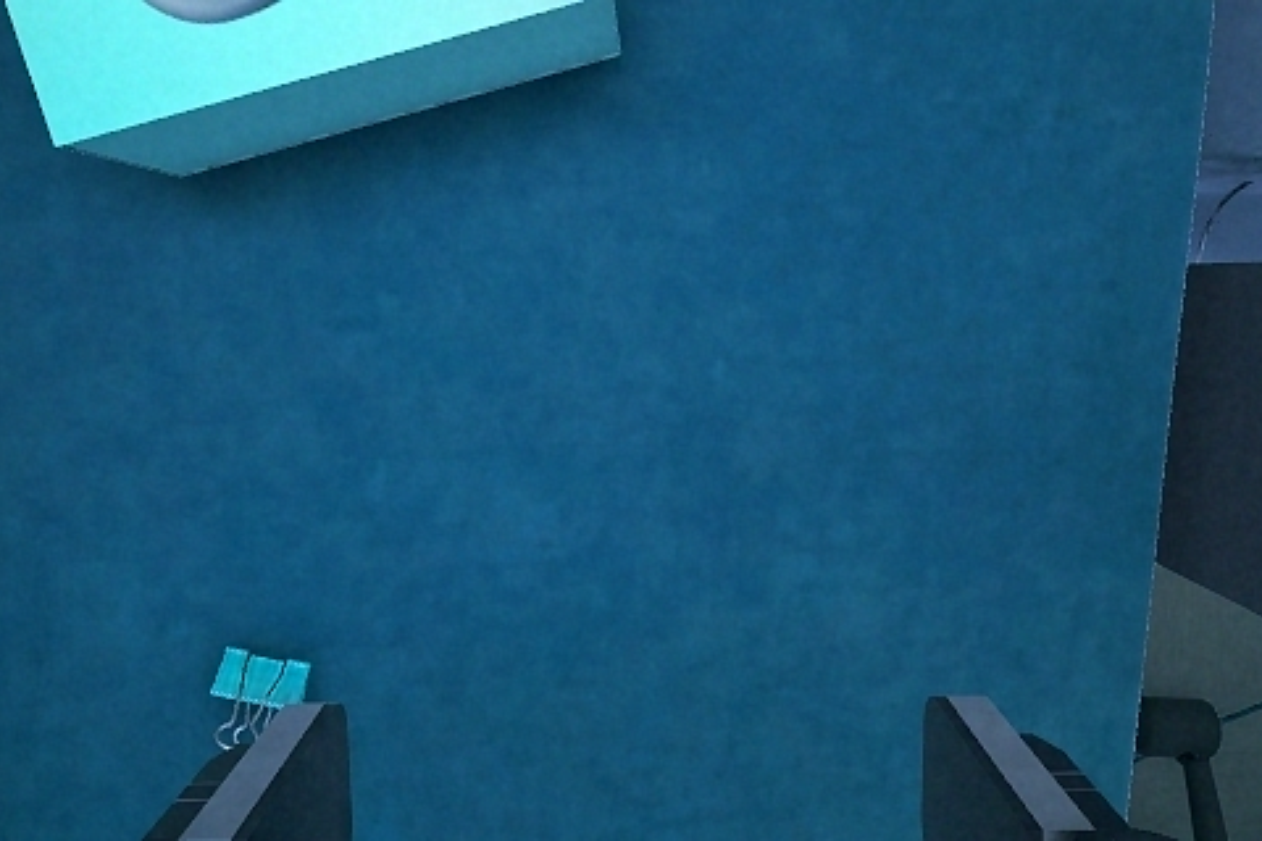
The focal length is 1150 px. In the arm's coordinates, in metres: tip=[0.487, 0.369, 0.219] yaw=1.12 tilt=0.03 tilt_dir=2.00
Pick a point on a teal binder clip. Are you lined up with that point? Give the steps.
Teal binder clip: at (290, 676)
Going straight down, the gripper lands at: (617, 450)
Offset right in the picture ≈ -0.123 m
Offset up in the picture ≈ -0.083 m
Picture right, in the arm's axes = (cos(yaw), sin(yaw)) = (cos(1.12), sin(1.12)) = (0.436, 0.900)
Picture up, in the arm's axes = (-sin(yaw), cos(yaw)) = (-0.900, 0.436)
Move = offset right · picture right + offset up · picture up = -0.123 · (0.436, 0.900) + (-0.083) · (-0.900, 0.436) = (0.021, -0.147) m
Target = tip + move = (0.487, 0.369) + (0.021, -0.147) = (0.508, 0.222) m
Distance to move = √(0.021² + (-0.147)²) = 0.148 m
Lined up (within 0.02 m)? 0.148 ≥ 0.02, so no
